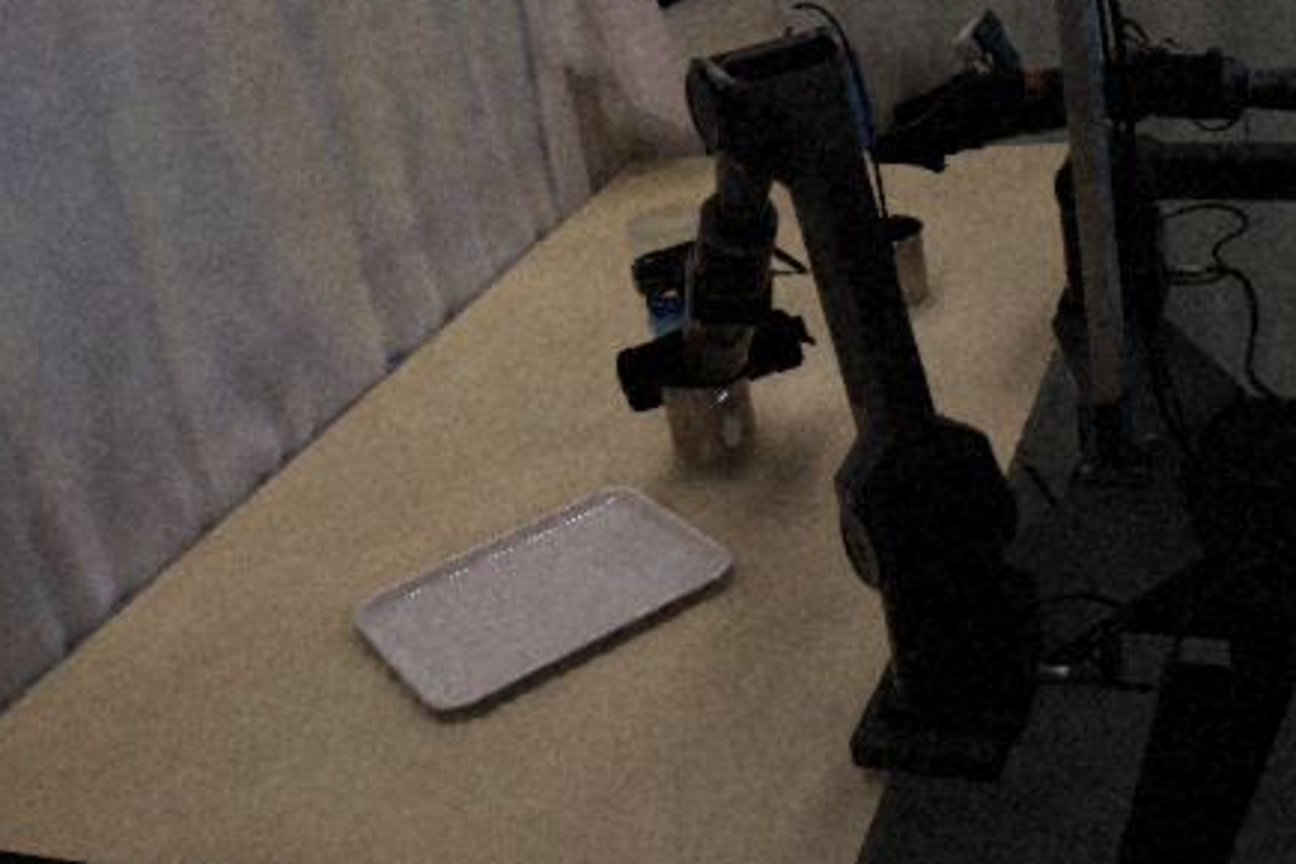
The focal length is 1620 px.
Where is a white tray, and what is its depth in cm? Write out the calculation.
Location: (588, 591)
Opposite edges: (390, 664), (681, 519)
Span in the image = √((681 - 390)² + (664 - 519)²) = 325 px
Actual span ≈ 25.9 cm
Distance = focal length · actual span / span in the image = 1620 · 25.9 / 325 = 129.1 cm
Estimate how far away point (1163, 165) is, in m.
1.457
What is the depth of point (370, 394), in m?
1.690
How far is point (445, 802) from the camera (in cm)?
106.9
